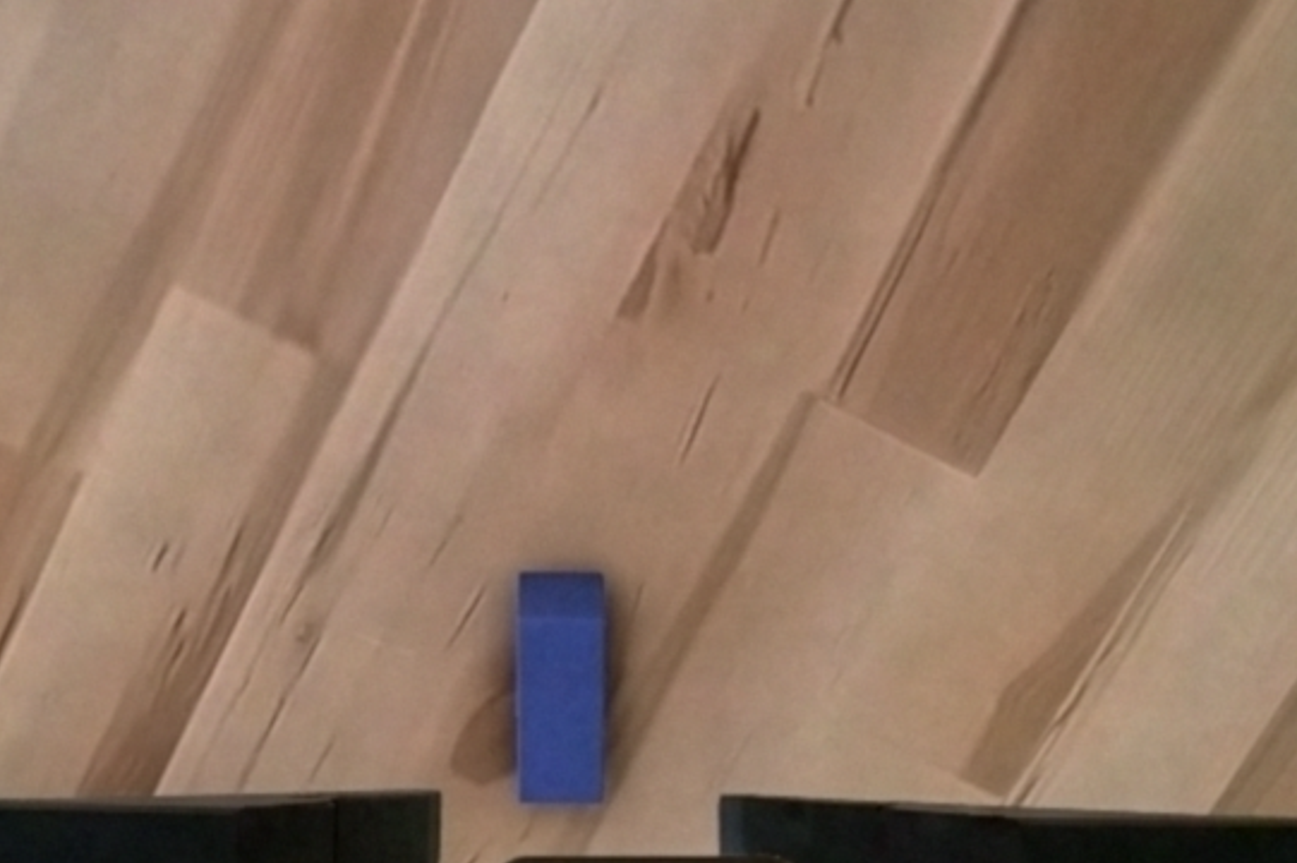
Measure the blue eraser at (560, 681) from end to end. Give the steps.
True size ≈ 5.2 cm
Opposite edges: (560, 571), (560, 802)
Size in the image = 802 - 571 = 231 px
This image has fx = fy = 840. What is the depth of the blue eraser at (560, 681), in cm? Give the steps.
Distance = focal length · true size / size in the image = 840 · 5.2 / 231 = 18.9 cm
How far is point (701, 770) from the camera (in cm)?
19.4
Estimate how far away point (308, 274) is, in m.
0.18
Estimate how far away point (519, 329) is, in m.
0.18
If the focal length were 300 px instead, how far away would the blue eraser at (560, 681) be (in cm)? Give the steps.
Distance = focal length · true size / size in the image = 300 · 5.2 / 231 = 6.8 cm
